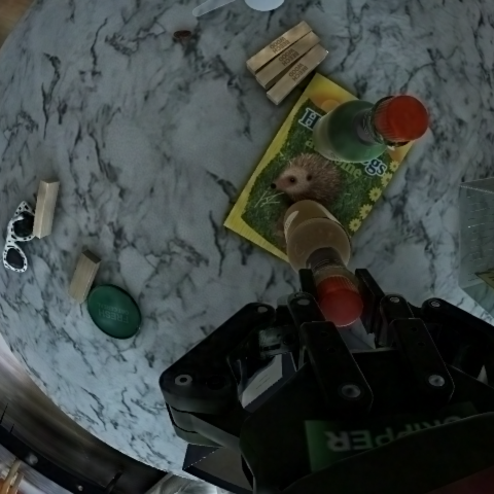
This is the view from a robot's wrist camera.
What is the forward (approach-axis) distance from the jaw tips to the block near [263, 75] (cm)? approximately 14.1 centimetres
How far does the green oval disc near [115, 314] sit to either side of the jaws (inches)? 9.8 inches left
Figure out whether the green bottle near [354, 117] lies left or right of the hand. right
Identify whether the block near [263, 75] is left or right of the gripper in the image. left
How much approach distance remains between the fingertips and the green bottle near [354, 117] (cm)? approximately 3.9 centimetres
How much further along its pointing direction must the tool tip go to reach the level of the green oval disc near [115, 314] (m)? approximately 0.157 metres
